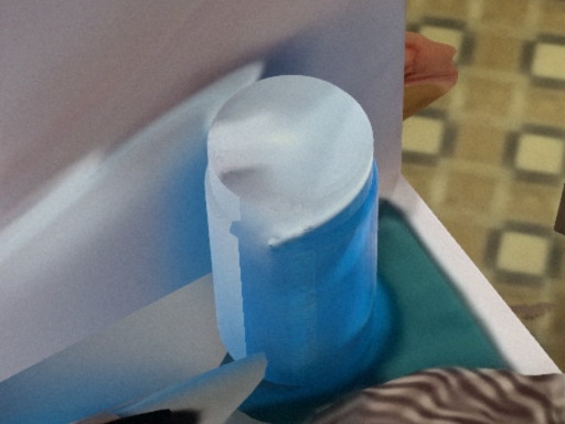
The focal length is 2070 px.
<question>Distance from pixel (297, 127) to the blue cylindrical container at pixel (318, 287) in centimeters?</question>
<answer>The real-world distance between the blue cylindrical container at pixel (318, 287) and pixel (297, 127) is approximately 8.8 centimetres.</answer>
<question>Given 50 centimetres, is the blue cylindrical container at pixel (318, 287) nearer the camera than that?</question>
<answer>no</answer>
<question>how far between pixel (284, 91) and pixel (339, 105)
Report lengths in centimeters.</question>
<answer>The distance from pixel (284, 91) to pixel (339, 105) is 3.0 centimetres.</answer>
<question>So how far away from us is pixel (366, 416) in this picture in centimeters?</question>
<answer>The z-distance from the camera to pixel (366, 416) is 111.8 centimetres.</answer>
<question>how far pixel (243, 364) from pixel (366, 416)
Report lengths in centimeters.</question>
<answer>Pixel (243, 364) and pixel (366, 416) sit about 7.3 centimetres from each other.</answer>
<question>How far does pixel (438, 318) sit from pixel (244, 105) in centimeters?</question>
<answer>The real-world distance between pixel (244, 105) and pixel (438, 318) is approximately 20.1 centimetres.</answer>
